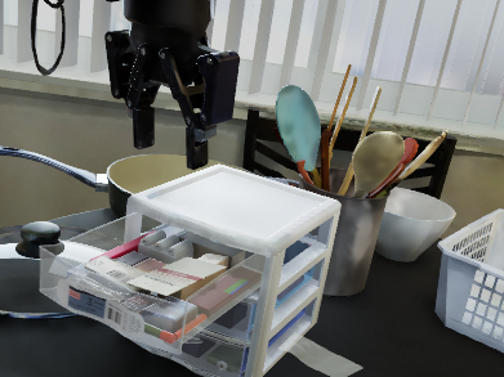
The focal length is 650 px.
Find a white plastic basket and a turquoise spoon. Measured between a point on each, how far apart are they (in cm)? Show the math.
White plastic basket: pixel (490, 315), depth ≈ 93.0 cm
Turquoise spoon: pixel (295, 117), depth ≈ 87.7 cm
Gap in the image plane ≈ 39.6 cm
Depth gap = 93.0 − 87.7 = 5.3 cm
Total distance = √(gap in the image plane² + depth gap²) = √(39.6² + 5.3²) = 40.0 cm
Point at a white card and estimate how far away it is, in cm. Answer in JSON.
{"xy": [173, 273], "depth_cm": 61.1}
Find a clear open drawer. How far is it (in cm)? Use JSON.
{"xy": [129, 308], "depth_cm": 54.0}
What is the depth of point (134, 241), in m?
0.69
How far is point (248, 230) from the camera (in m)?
0.66
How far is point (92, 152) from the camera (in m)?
1.49
